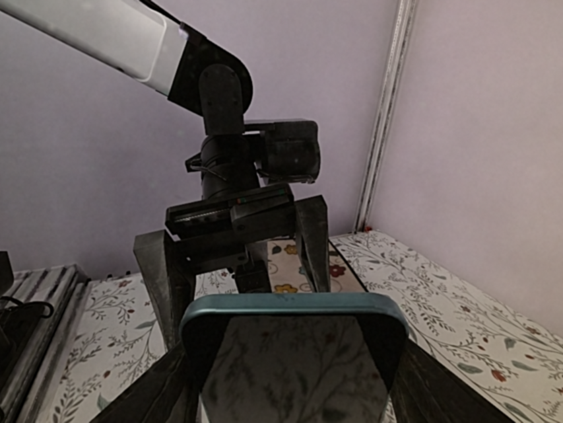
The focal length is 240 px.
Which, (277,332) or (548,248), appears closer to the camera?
(277,332)

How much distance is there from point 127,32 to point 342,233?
71.0 centimetres

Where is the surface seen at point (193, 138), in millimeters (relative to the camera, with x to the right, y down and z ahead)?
(-183, -151, 499)

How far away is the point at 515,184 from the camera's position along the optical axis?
442mm

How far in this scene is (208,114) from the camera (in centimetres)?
21.0

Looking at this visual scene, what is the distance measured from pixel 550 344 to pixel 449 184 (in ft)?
1.014

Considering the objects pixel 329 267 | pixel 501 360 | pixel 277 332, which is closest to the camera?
pixel 277 332

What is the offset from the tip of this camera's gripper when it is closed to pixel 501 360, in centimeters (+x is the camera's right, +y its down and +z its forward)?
(31.3, 16.4, 26.6)

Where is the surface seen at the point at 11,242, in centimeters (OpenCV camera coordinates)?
(-50.1, 5.8, 43.9)

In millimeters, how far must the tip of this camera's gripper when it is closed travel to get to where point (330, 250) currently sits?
494

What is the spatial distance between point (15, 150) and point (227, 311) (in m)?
0.551

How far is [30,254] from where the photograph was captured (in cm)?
45.8

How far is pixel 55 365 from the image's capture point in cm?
33.3

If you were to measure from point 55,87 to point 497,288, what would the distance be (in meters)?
0.863

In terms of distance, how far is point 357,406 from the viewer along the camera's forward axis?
0.307 ft

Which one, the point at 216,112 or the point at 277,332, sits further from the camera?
the point at 216,112

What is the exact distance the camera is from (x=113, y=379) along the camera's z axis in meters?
0.297

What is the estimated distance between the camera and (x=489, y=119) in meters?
0.464

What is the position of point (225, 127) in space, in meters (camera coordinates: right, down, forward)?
(-0.051, -0.075, 0.218)

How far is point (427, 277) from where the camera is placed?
0.535 metres

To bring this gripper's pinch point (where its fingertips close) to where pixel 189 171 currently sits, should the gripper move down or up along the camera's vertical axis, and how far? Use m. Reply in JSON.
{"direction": "up", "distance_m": 0.095}

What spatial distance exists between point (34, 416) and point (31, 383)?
0.125 metres

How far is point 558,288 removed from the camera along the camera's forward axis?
410mm

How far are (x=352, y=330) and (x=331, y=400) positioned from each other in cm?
4.0

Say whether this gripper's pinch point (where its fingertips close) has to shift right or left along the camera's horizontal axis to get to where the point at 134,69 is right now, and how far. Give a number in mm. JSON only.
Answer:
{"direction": "left", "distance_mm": 121}

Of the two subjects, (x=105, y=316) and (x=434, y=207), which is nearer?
(x=105, y=316)

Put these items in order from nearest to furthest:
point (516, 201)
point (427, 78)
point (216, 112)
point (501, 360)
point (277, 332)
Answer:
point (277, 332) < point (216, 112) < point (501, 360) < point (516, 201) < point (427, 78)
